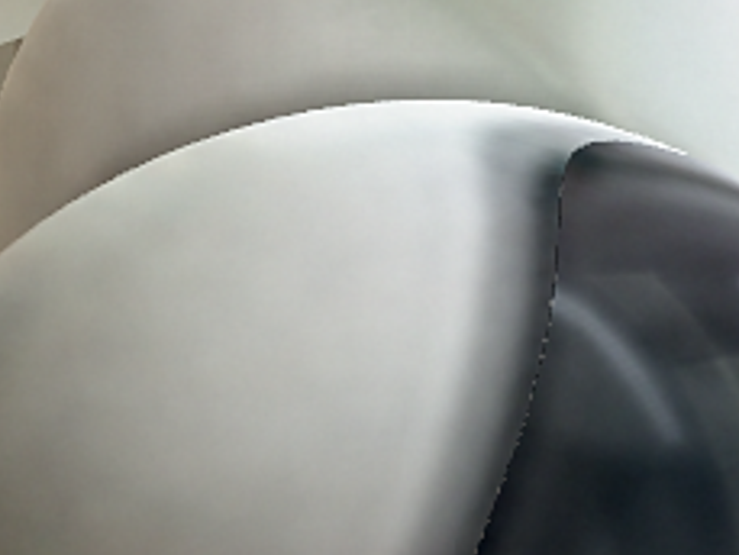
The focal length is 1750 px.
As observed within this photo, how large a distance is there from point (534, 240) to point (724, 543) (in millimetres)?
19

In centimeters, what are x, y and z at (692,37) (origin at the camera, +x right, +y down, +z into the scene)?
(2.4, -1.8, 13.3)

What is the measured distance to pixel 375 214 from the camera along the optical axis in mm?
94

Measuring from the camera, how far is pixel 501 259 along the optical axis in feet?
0.298

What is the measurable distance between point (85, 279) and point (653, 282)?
31 millimetres

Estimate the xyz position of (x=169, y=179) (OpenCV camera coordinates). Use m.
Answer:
(-0.012, -0.006, 0.102)

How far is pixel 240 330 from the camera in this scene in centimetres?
8.8

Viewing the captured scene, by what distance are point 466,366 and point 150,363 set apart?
1.6cm

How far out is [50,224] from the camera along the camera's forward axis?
0.348 feet

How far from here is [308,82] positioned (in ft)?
0.399

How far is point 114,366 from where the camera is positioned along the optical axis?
0.293 ft

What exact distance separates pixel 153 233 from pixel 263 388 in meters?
0.015

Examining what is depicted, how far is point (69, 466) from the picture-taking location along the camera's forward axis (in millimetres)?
87

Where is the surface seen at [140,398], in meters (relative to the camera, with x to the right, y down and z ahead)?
(-0.012, 0.006, 0.087)

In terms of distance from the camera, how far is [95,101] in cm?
13.1

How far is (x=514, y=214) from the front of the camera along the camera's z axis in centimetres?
9.4

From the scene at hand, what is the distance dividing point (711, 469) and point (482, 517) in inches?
0.47
